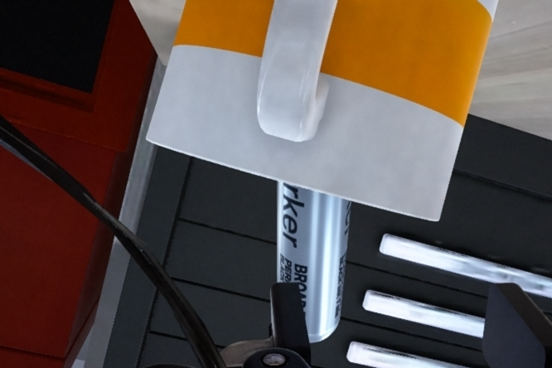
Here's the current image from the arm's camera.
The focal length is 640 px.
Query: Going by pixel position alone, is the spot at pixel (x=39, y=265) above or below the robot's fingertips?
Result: In the camera image, the spot at pixel (x=39, y=265) is above the robot's fingertips.
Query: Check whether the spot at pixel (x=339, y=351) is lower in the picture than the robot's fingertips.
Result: Yes.
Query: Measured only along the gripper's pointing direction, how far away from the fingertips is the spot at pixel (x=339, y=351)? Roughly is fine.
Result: About 37 centimeters, forward only.
